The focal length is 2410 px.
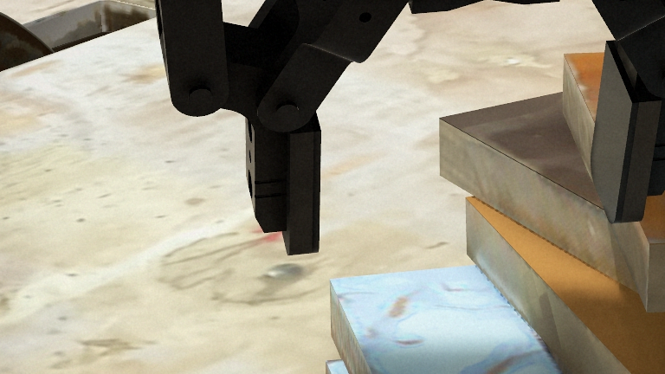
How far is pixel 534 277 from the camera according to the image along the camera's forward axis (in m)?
0.670

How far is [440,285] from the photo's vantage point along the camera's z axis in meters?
0.710

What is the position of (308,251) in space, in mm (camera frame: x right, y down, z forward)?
(-5, 14, 527)

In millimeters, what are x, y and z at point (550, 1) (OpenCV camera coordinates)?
(45, -38, 494)

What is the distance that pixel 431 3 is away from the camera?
48.9 centimetres

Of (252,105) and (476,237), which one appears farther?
(476,237)

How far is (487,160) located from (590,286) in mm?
67

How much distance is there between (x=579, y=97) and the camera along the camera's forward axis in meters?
0.695

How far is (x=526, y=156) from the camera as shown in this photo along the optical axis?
2.288ft

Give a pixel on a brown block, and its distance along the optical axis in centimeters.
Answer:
[526, 157], 69.7 centimeters

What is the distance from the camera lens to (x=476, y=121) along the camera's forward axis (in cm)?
72.6

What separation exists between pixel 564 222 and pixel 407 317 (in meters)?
0.053

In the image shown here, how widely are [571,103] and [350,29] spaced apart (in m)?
0.242

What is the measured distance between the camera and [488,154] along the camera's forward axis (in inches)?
27.86

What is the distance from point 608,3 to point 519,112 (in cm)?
24.5

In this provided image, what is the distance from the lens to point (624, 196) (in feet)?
1.746

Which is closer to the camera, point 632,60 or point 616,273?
point 632,60

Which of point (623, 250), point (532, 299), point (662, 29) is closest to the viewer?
point (662, 29)
